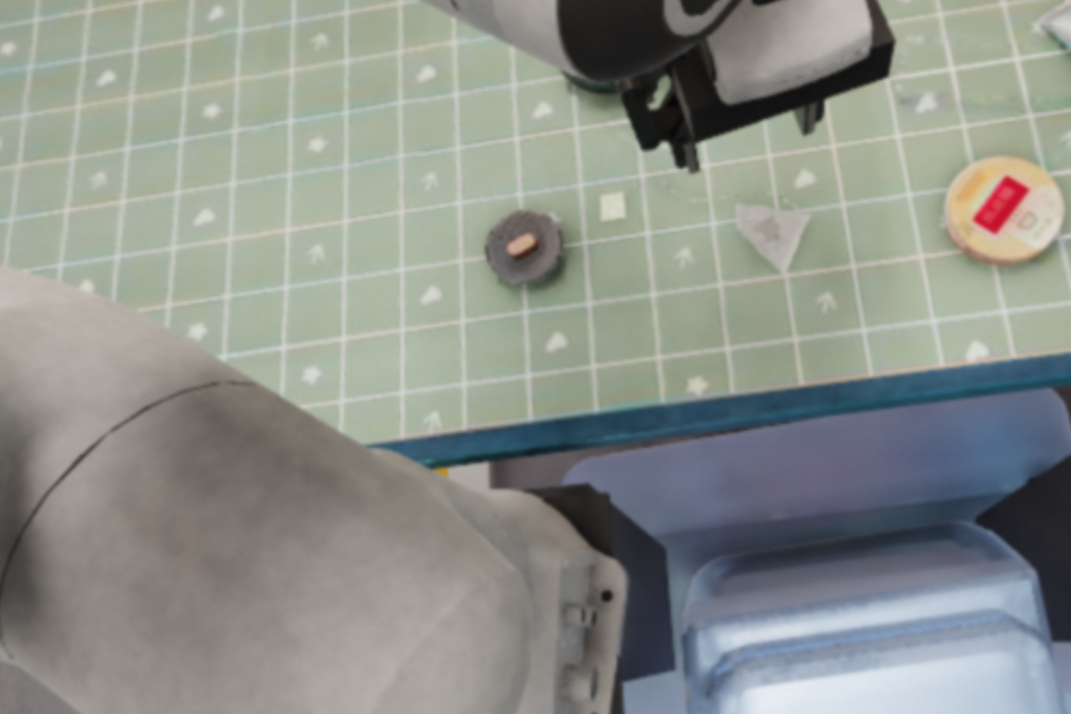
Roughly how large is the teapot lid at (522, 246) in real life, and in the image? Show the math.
Real size ≈ 6.0 cm
Edges: (484, 246), (562, 246)
Size in pixels = 562 - 484 = 78 px
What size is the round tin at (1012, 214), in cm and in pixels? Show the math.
Real size ≈ 8.0 cm
Edges: (952, 184), (1055, 236)
Size in pixels = sqrt((1055 - 952)^2 + (236 - 184)^2) = 115 px
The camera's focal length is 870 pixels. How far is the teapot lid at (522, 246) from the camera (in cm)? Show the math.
Distance from the camera = focal length * real size / size in pixels = 870 * 6.0 / 78 = 66.9 cm
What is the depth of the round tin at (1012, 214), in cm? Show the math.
Distance from the camera = focal length * real size / size in pixels = 870 * 8.0 / 115 = 60.5 cm
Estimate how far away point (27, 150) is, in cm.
75.8
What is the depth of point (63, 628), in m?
0.230
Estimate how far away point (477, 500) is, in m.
0.457
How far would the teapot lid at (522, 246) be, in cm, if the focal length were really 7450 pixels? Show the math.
Distance from the camera = focal length * real size / size in pixels = 7450 * 6.0 / 78 = 573.1 cm
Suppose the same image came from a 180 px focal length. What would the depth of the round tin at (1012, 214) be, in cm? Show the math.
Distance from the camera = focal length * real size / size in pixels = 180 * 8.0 / 115 = 12.5 cm
